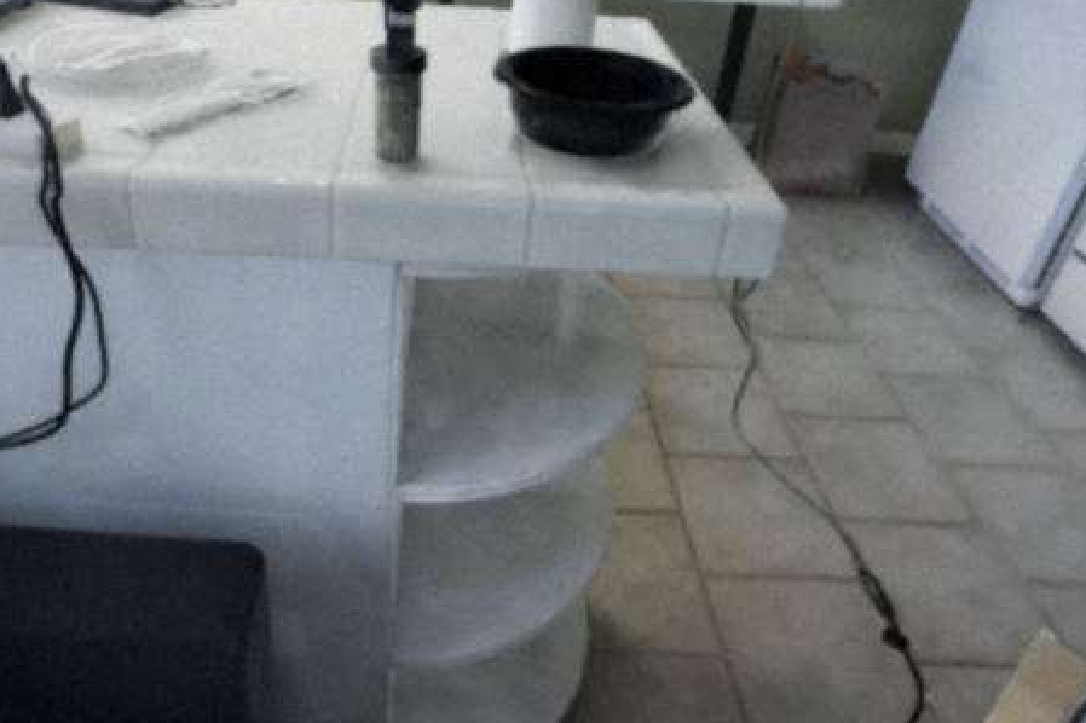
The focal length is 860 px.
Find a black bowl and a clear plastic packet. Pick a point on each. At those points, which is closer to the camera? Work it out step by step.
Black bowl: pixel (598, 119), depth ≈ 71.6 cm
Clear plastic packet: pixel (267, 88), depth ≈ 80.7 cm
Comparison: 71.6 < 80.7
Closer: black bowl
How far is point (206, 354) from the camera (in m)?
0.749
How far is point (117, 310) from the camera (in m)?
0.725
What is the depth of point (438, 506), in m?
1.164
